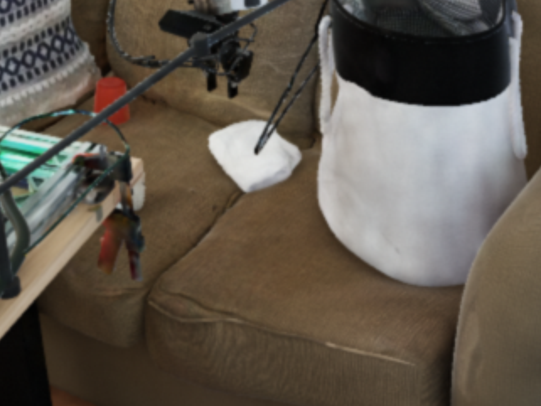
From where the picture was taken, the black hanger near [260, 142] is about 7.5 feet away.
The z-distance from the camera to the spot at pixel [400, 86] is 7.1 feet.
Of the spot at pixel [412, 255] and the spot at pixel [540, 304], the one sitting further away is the spot at pixel [412, 255].
Relative to the camera, the spot at pixel [59, 98] is deeper than the spot at pixel [467, 74] by 2.5 feet.
The depth of the spot at pixel [179, 275] is 7.9 feet.
In this image, the depth of the spot at pixel [489, 140] is roughly 7.4 feet.
